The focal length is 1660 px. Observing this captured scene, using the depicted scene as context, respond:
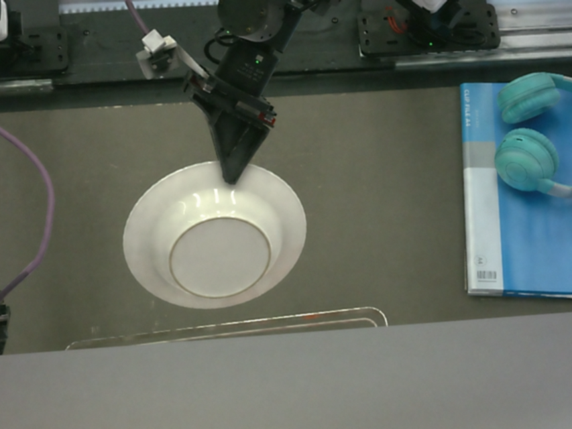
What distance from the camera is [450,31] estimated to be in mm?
2338

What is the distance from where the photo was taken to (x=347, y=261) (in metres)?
2.213

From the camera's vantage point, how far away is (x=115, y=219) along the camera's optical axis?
87.56 inches

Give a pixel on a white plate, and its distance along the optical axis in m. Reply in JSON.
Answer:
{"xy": [210, 218], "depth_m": 1.840}

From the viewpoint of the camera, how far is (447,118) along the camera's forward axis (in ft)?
7.601

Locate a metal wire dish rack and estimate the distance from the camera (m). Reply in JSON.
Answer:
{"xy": [157, 333], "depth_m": 2.035}

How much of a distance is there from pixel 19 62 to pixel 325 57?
429mm

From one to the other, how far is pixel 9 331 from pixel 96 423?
864mm

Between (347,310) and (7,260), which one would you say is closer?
(347,310)

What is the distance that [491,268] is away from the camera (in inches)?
86.72

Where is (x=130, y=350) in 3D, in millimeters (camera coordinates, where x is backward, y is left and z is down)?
(-1171, 110, 96)

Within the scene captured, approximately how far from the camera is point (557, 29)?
2.394 metres

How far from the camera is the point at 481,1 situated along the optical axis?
2383 millimetres

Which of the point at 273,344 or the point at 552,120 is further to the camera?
the point at 552,120

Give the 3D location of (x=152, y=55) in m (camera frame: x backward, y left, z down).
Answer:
(-1.789, 0.144, -0.172)

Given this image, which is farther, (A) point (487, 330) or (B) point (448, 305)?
(B) point (448, 305)

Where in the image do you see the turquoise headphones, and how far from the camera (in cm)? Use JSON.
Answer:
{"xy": [524, 149], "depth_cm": 218.9}

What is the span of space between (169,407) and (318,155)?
3.370ft

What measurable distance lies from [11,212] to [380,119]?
0.525 metres

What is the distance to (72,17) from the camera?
235.1cm
